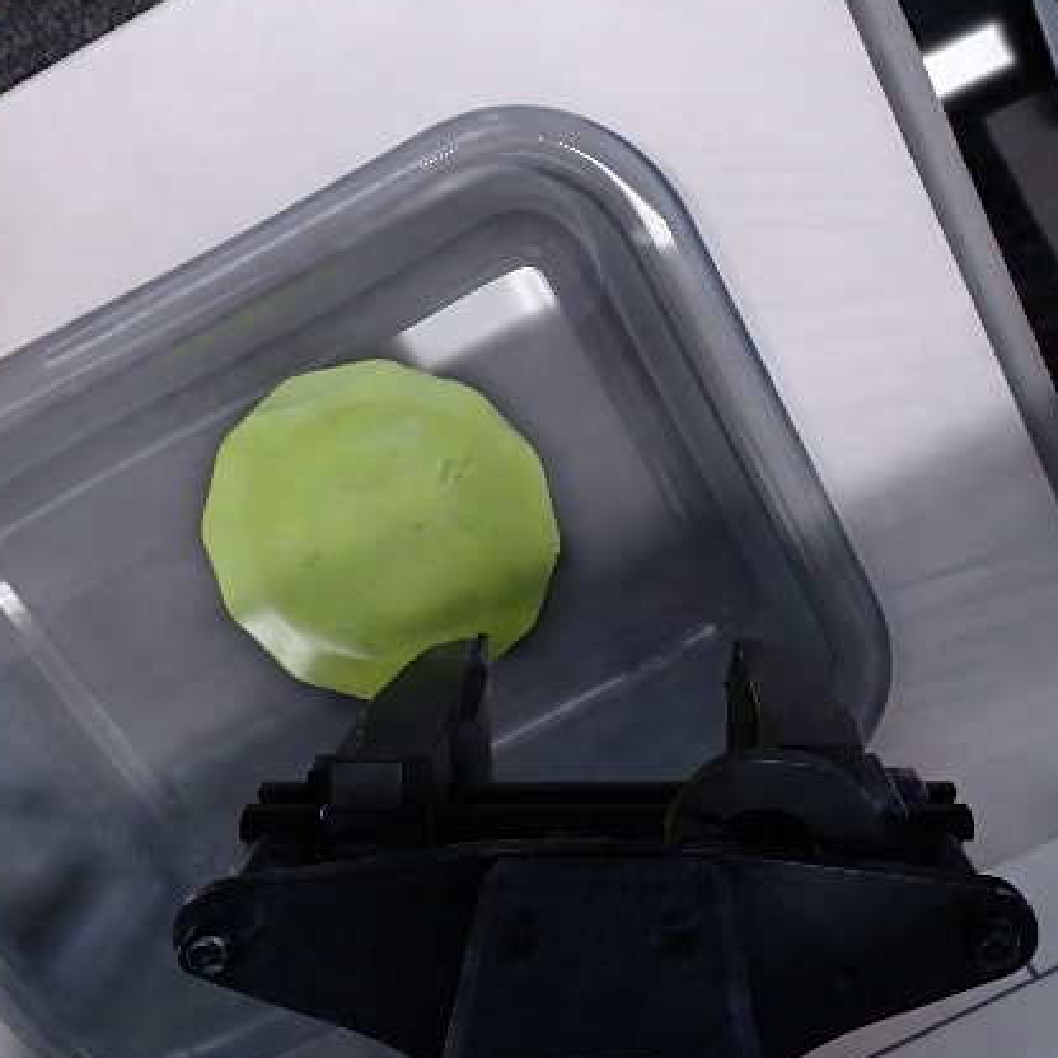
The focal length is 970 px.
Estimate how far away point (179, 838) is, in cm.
30.1
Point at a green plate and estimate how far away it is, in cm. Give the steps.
Position in the image: (314, 515)
Edges: (216, 572), (543, 473)
Span in pixels = sqrt((543 - 216)**2 + (572 - 473)**2) = 342 px
True span ~ 9.7 cm
Distance = focal length * true span / span in pixels = 970 * 9.7 / 342 = 27.5 cm
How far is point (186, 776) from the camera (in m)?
0.299
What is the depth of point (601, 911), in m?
0.101
